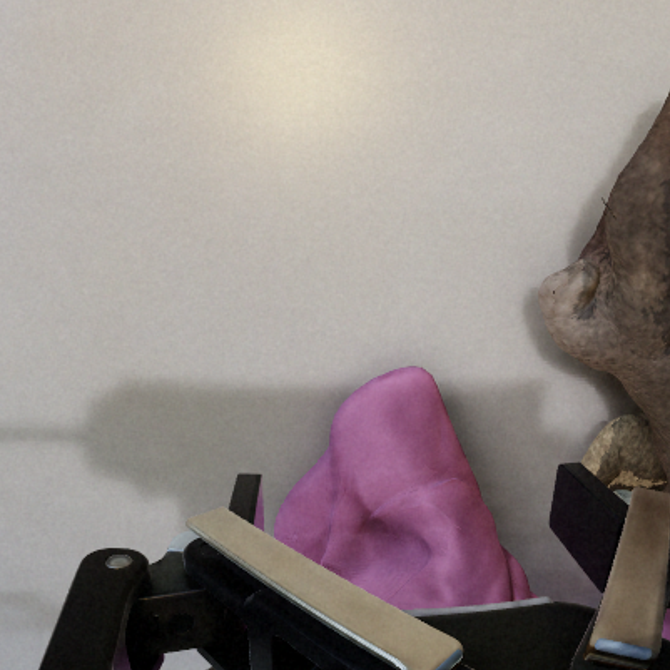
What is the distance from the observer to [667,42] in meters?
0.20

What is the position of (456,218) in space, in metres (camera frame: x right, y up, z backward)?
(0.046, 0.043, -0.206)

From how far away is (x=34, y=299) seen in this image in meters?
0.20

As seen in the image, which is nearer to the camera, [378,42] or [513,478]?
[378,42]

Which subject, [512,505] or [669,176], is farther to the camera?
[512,505]

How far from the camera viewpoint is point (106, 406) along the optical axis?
0.687 ft

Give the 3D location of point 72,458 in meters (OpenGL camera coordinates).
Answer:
(-0.107, -0.051, -0.212)

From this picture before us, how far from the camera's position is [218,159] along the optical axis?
0.20m

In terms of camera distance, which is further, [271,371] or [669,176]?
[271,371]

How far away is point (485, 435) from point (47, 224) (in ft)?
0.62

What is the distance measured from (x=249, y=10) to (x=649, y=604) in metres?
0.21

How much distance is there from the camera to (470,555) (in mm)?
178

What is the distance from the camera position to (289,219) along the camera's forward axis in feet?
0.66

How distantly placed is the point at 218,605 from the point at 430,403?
112mm

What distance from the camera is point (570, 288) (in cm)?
18.3

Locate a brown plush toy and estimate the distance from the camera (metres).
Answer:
(612, 306), 0.179 metres

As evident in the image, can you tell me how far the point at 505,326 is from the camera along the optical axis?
21.5 cm

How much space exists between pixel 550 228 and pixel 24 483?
241 mm
